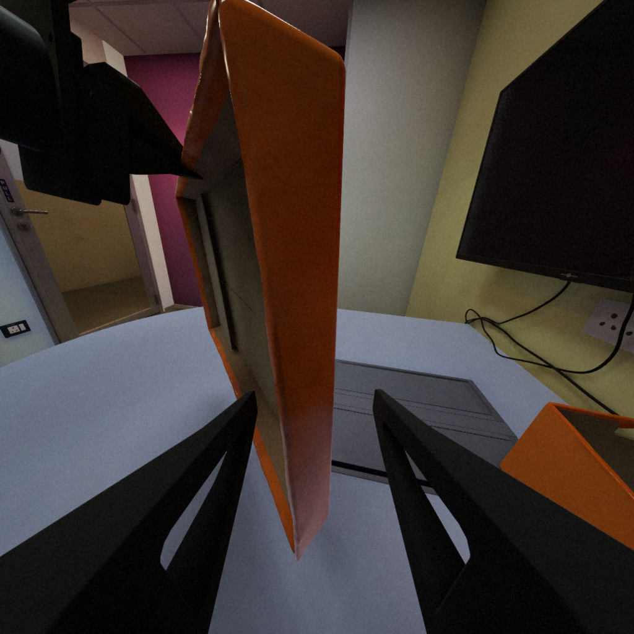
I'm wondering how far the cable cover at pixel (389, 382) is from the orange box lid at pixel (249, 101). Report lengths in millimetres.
562
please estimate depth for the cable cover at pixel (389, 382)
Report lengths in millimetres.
527
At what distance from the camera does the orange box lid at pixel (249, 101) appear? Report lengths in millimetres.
46
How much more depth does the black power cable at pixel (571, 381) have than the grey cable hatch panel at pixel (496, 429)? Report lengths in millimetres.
84
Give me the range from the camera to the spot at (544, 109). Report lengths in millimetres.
520
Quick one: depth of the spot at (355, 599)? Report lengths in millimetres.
213
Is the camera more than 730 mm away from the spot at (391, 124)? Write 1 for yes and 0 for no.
1
